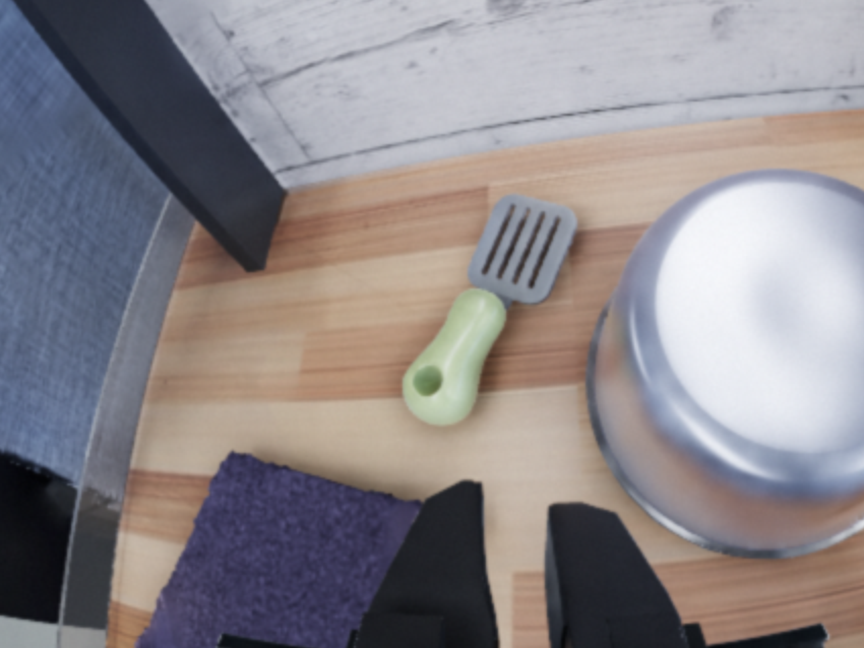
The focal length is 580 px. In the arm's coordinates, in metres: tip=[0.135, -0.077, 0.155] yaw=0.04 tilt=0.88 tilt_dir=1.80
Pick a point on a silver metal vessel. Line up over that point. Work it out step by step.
Silver metal vessel: at (832, 307)
Going straight down, the gripper lands at: (554, 545)
Error right in the picture: about 0.081 m
Error up in the picture: about 0.046 m
Picture right, in the arm's axes = (cos(yaw), sin(yaw)) = (cos(0.04), sin(0.04)) = (0.999, 0.040)
Picture up, in the arm's axes = (-sin(yaw), cos(yaw)) = (-0.040, 0.999)
Move = error right * picture right + error up * picture up = 0.081 * (0.999, 0.040) + 0.046 * (-0.040, 0.999) = (0.079, 0.049) m
New position = tip + move = (0.135, -0.077) + (0.079, 0.049) = (0.214, -0.028) m
Distance to move = sqrt(0.079^2 + 0.049^2) = 0.093 m
Already lined up (within 0.02 m)? 0.093 >= 0.02, so no
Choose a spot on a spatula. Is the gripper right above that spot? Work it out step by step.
Spatula: at (458, 352)
Going straight down, the gripper lands at: (554, 545)
Error right in the picture: about -0.025 m
Error up in the picture: about 0.059 m
Picture right, in the arm's axes = (cos(yaw), sin(yaw)) = (cos(0.04), sin(0.04)) = (0.999, 0.040)
Picture up, in the arm's axes = (-sin(yaw), cos(yaw)) = (-0.040, 0.999)
Move = error right * picture right + error up * picture up = -0.025 * (0.999, 0.040) + 0.059 * (-0.040, 0.999) = (-0.027, 0.058) m
New position = tip + move = (0.135, -0.077) + (-0.027, 0.058) = (0.108, -0.019) m
Distance to move = sqrt((-0.027)^2 + 0.058^2) = 0.064 m
Lined up (within 0.02 m)? 0.064 >= 0.02, so no
